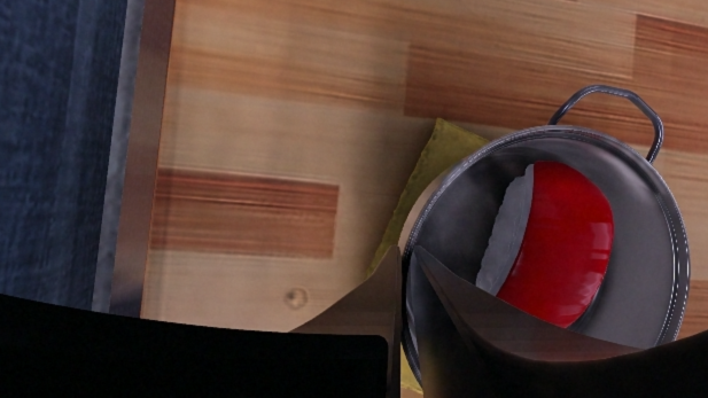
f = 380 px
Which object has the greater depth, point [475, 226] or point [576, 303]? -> Point [475, 226] is further.
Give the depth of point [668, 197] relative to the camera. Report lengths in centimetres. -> Close to 11.3 cm.
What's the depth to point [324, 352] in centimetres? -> It's about 2.2 cm away.
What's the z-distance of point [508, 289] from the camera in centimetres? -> 11.3 cm from the camera.
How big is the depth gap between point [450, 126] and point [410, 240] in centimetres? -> Around 4.7 cm, I think.
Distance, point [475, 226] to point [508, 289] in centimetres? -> approx 3.0 cm
